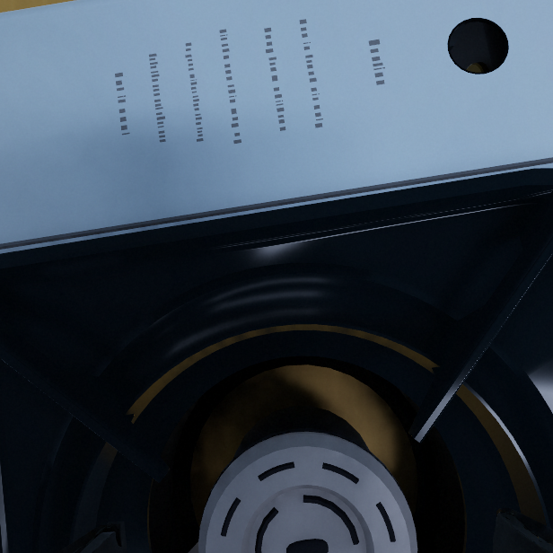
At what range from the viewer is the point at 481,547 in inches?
5.48

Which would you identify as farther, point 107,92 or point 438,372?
point 107,92

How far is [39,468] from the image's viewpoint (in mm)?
136

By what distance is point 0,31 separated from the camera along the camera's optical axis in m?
0.151

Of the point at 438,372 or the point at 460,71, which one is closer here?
the point at 438,372

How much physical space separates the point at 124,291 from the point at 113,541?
7.9 cm

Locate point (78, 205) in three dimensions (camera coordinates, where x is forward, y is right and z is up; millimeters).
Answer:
(143, -69, 25)

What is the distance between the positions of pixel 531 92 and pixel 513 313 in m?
0.077

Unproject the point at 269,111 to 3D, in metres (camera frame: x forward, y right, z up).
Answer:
(0.143, -0.002, 0.058)

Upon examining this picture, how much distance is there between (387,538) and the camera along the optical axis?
12.1cm

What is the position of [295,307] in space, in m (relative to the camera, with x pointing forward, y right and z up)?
(0.145, 0.007, -0.011)

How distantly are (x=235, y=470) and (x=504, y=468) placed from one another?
0.093 m

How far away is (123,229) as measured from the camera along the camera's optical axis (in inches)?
5.53

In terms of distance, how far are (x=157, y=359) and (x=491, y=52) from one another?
0.583 feet

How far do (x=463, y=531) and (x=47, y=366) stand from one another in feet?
0.500

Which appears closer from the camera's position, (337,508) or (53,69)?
(337,508)

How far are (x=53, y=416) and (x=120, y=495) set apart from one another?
1.47 inches

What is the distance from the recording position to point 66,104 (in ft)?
0.481

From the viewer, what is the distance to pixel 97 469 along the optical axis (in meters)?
0.123

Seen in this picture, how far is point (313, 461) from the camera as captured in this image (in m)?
0.124

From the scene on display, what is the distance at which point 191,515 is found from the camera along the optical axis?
177mm
